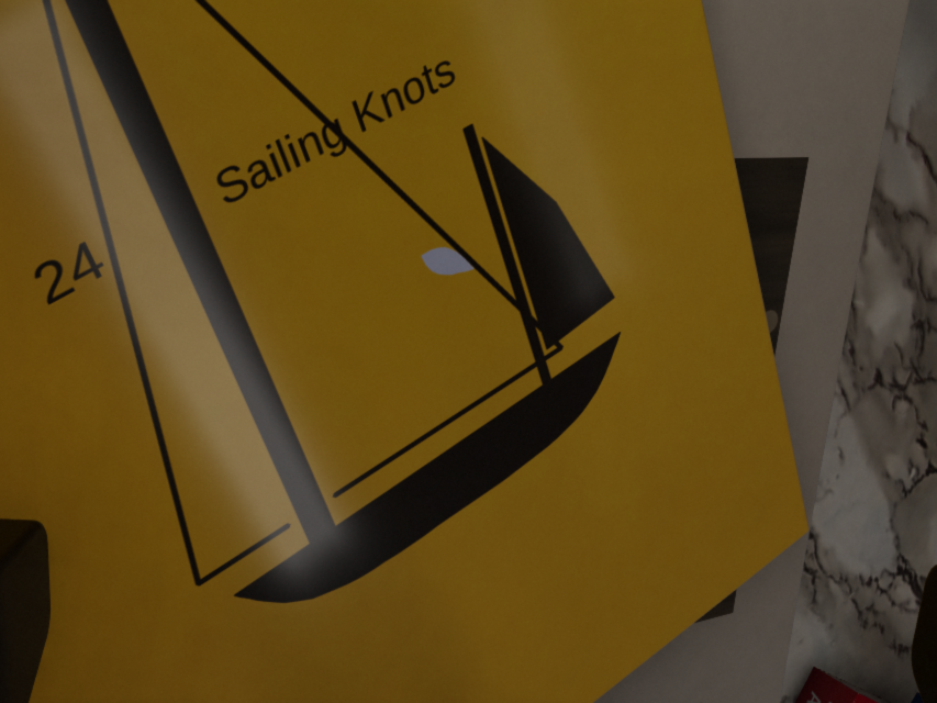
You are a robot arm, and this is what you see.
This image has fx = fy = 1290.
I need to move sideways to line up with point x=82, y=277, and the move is two inches to the left.
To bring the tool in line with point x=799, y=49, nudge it right.
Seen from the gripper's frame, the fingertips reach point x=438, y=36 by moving zero inches to the left, two inches up and three inches forward.
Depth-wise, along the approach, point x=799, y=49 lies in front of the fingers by five inches.
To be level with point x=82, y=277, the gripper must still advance two inches.
